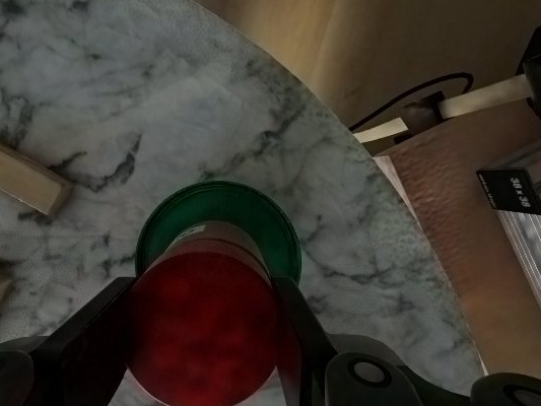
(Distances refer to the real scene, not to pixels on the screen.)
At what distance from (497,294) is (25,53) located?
44.7 cm

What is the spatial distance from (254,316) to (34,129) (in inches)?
8.66

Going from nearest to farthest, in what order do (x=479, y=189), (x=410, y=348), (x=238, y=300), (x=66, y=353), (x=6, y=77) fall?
(x=66, y=353) → (x=238, y=300) → (x=6, y=77) → (x=410, y=348) → (x=479, y=189)

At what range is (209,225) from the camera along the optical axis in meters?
0.103

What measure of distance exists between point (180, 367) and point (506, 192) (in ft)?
0.920

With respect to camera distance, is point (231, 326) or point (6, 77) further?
point (6, 77)

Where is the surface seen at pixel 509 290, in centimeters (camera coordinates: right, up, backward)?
(20.8, -7.6, -28.3)

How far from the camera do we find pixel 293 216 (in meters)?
0.213

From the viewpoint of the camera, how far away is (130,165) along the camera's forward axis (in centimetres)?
18.7

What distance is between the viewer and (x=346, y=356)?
0.046 meters

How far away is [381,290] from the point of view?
0.760 ft

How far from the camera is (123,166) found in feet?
0.609

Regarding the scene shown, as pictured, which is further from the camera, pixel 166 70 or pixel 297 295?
pixel 166 70

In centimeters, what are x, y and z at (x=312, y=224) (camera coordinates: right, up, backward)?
(2.8, -1.5, -21.6)

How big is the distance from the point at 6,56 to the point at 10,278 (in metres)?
0.170

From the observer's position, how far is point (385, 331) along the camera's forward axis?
0.773ft

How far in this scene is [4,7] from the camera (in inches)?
6.20

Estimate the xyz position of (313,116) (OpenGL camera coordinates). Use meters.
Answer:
(0.029, 0.069, -0.207)

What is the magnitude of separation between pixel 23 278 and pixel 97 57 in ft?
0.592

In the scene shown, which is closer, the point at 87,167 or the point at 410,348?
the point at 87,167

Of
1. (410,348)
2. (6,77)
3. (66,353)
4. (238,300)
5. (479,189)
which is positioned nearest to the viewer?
(66,353)

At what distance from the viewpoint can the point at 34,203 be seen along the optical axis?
0.163 meters

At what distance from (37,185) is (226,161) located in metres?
0.137
